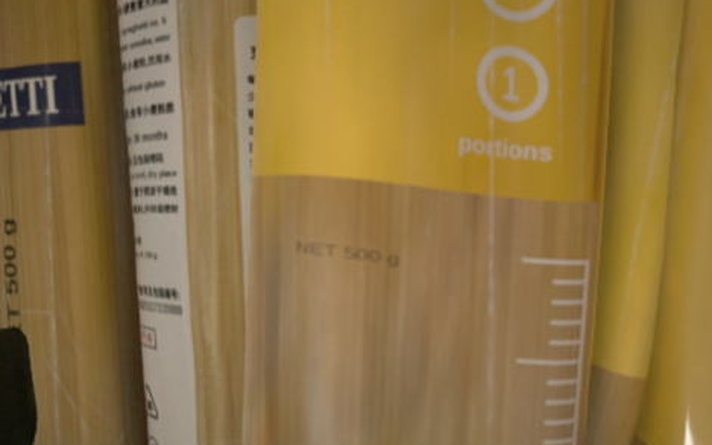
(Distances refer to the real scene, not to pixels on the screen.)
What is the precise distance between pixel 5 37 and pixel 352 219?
12.2cm

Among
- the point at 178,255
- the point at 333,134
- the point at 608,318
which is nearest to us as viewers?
the point at 333,134

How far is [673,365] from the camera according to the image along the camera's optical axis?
5.85 inches

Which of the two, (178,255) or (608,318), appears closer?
(608,318)

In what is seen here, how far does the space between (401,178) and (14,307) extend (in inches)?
4.95

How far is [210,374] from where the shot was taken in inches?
6.88

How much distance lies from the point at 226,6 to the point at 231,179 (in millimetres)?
40

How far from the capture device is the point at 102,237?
193 millimetres

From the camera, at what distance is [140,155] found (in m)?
0.184

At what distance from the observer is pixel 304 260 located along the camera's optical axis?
137 millimetres

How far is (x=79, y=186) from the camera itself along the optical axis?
0.626 ft

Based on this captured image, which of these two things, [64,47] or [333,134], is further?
[64,47]

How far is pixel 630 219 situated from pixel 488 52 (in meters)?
0.048

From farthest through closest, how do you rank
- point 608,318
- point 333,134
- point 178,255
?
point 178,255
point 608,318
point 333,134

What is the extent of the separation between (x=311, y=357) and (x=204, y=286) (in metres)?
0.047

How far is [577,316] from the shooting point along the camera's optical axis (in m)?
0.144

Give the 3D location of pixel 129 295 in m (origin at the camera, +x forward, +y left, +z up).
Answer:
(0.199, 0.061, -0.020)

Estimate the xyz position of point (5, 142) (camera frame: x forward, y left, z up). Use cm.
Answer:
(19.8, 9.5, 2.2)

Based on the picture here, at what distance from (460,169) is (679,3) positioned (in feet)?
0.187

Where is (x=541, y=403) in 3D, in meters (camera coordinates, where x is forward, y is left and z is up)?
(0.144, -0.037, -0.036)

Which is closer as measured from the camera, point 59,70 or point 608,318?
point 608,318

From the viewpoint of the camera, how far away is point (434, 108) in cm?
13.3

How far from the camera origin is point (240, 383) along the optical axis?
6.77 inches
